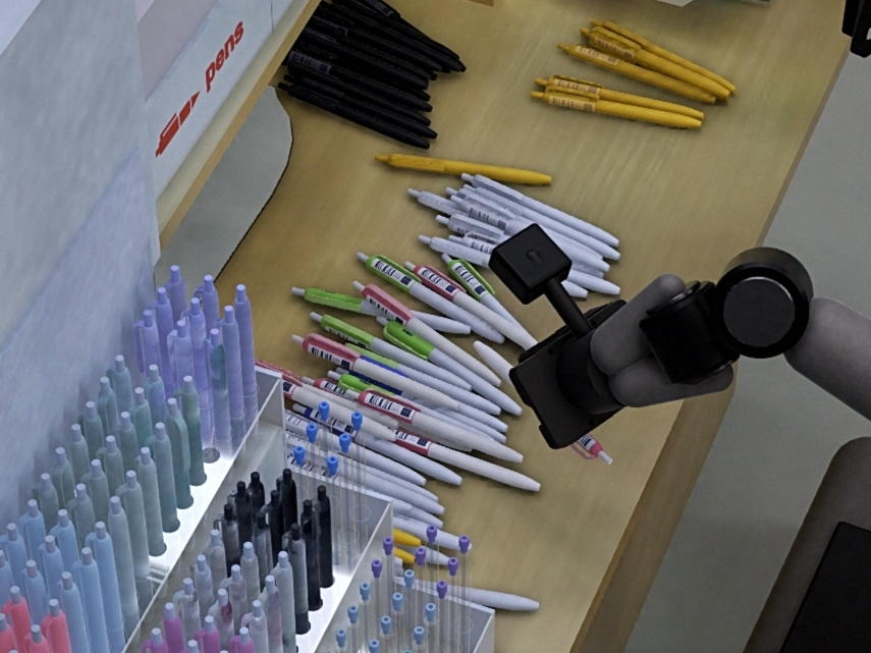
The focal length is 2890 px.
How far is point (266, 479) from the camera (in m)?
1.916
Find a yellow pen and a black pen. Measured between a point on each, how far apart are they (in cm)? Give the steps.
Yellow pen: pixel (612, 97), depth ≈ 240.6 cm
Black pen: pixel (402, 99), depth ≈ 238.9 cm
Gap across the image ≈ 17.4 cm
Depth gap = 240.6 − 238.9 = 1.7 cm
Total distance = √(gap across the image² + depth gap²) = √(17.4² + 1.7²) = 17.5 cm
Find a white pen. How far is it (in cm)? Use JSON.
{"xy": [494, 394], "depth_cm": 218.3}
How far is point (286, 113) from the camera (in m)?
2.392
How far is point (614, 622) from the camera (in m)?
2.832
